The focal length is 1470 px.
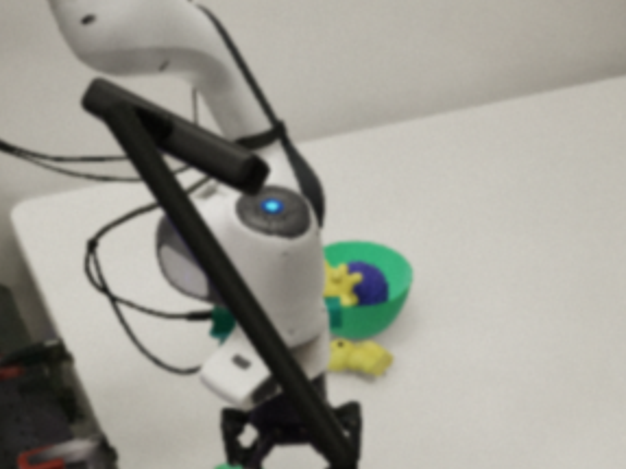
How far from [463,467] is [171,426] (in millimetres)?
371

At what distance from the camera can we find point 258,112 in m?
1.418

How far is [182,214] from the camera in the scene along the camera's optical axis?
106.3 centimetres

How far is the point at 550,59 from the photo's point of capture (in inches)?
99.30

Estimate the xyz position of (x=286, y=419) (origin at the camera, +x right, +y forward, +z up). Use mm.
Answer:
(-25, 1419, -180)

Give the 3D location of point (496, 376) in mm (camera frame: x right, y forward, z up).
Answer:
(240, 1941, -187)

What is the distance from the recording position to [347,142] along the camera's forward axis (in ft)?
7.930

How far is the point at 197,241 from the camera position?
3.496ft

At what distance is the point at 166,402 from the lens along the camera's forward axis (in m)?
1.892

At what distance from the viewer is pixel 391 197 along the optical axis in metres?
2.287

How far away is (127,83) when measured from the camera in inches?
88.03
